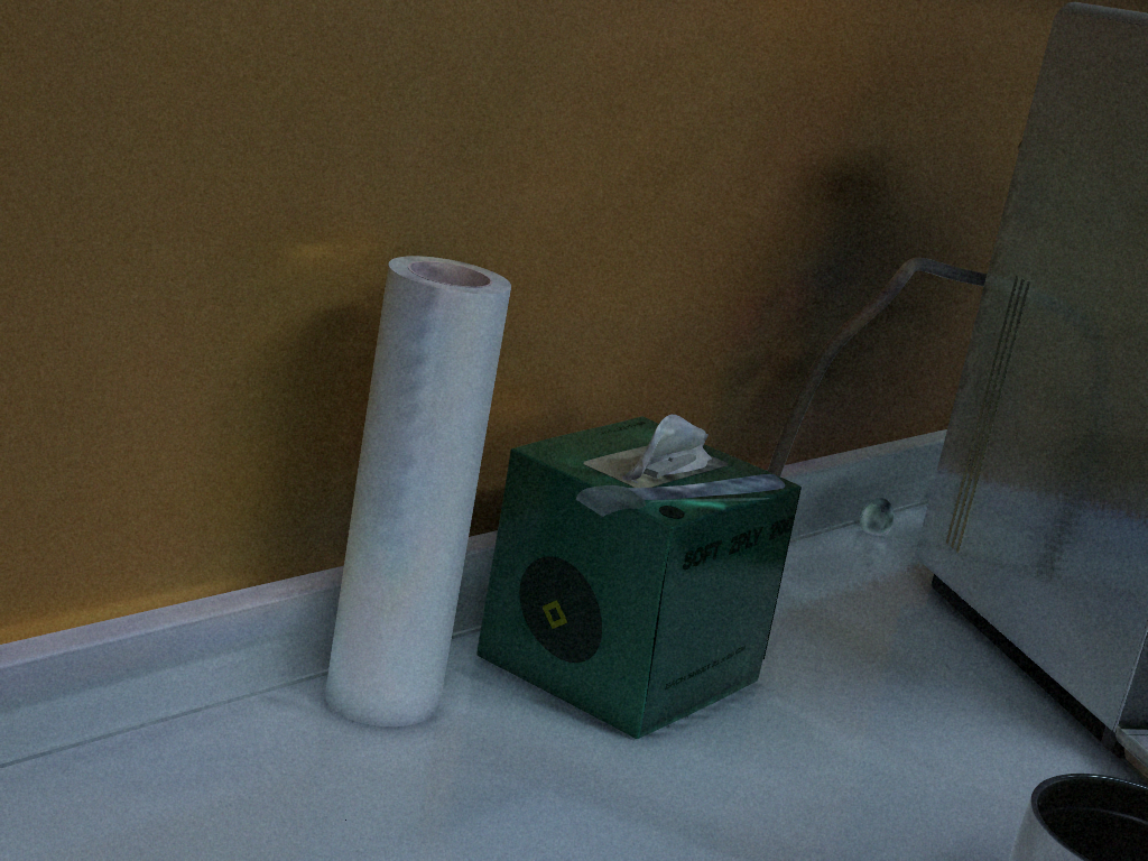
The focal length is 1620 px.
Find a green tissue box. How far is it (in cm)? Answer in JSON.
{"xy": [636, 651], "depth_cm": 79.0}
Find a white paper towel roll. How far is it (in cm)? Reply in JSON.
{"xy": [403, 491], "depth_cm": 73.1}
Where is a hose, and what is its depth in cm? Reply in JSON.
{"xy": [803, 400], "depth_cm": 100.0}
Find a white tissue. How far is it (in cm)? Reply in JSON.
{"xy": [663, 455], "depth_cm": 82.0}
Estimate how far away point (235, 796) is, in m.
0.69
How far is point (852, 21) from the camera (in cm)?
100.6
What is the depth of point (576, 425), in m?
0.94
